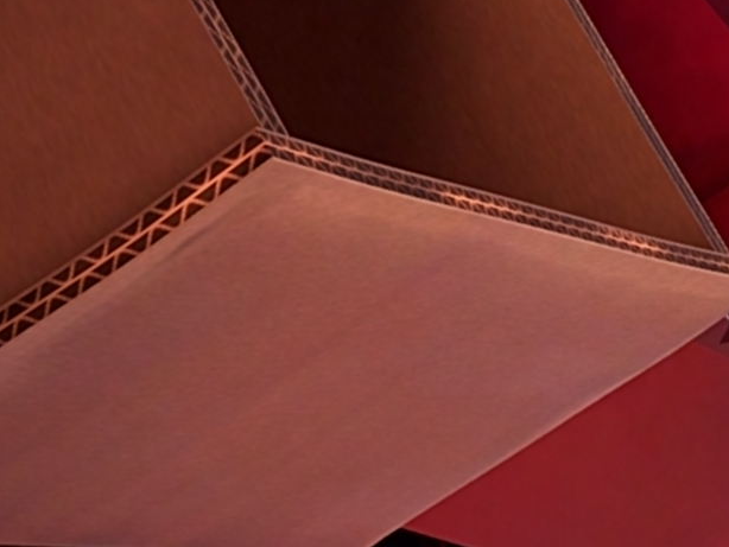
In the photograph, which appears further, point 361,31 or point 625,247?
point 361,31

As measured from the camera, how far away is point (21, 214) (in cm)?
39.1

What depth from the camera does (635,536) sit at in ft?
2.12

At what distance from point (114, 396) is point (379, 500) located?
0.11m

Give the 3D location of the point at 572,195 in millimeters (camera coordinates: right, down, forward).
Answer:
(29, -11, 521)

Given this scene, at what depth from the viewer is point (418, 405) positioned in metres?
0.48

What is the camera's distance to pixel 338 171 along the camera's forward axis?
389 millimetres

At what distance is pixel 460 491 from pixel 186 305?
0.659ft

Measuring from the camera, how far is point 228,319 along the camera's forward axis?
0.41 m

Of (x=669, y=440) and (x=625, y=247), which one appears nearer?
(x=625, y=247)

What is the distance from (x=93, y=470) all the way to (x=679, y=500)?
22.1 centimetres

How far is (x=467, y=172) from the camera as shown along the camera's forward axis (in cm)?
52.8

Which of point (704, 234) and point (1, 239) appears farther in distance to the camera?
point (704, 234)

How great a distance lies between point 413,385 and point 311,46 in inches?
3.18

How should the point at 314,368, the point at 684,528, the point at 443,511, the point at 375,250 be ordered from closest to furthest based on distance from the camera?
the point at 375,250
the point at 314,368
the point at 443,511
the point at 684,528

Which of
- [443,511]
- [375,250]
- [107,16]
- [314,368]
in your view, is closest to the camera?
[107,16]

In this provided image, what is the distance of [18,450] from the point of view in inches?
16.38

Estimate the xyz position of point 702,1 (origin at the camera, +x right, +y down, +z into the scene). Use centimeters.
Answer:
(6.5, -5.2, 72.6)

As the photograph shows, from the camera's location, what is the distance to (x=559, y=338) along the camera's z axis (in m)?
0.49

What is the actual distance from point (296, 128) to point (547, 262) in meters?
0.09

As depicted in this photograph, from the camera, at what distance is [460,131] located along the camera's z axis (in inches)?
20.81

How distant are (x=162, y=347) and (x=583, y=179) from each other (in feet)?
0.41

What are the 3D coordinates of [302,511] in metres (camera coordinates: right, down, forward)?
(-0.008, 0.032, 0.501)
